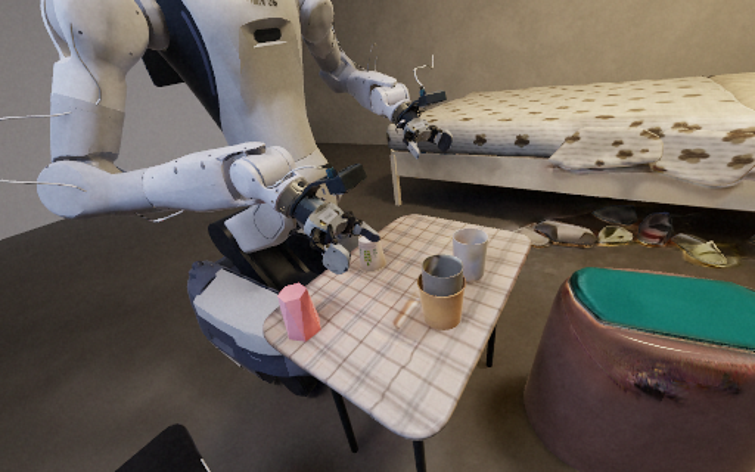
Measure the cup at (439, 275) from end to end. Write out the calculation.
Physical size ≈ 6.9 cm
Edges: (421, 275), (462, 275)
Size in pixels = 462 - 421 = 41 px
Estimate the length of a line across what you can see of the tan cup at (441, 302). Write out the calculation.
Physical size ≈ 7.5 cm
Edges: (420, 302), (462, 303)
Size in pixels = sqrt((462 - 420)^2 + (303 - 302)^2) = 42 px
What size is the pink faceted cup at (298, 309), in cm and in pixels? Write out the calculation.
Physical size ≈ 11.3 cm
Edges: (291, 284), (307, 340)
Size in pixels = sqrt((307 - 291)^2 + (340 - 284)^2) = 58 px
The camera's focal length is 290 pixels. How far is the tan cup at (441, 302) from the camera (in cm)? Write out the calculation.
Distance = focal length * physical size / size in pixels = 290 * 7.5 / 42 = 51.8 cm
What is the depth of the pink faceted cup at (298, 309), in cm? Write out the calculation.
Distance = focal length * physical size / size in pixels = 290 * 11.3 / 58 = 56.5 cm
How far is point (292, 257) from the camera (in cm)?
114.0
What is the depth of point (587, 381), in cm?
62.2
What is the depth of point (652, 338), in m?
0.539
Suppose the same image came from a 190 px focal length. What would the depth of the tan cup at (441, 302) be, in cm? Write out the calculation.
Distance = focal length * physical size / size in pixels = 190 * 7.5 / 42 = 33.9 cm
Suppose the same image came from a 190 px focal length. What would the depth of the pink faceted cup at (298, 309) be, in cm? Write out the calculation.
Distance = focal length * physical size / size in pixels = 190 * 11.3 / 58 = 37.0 cm
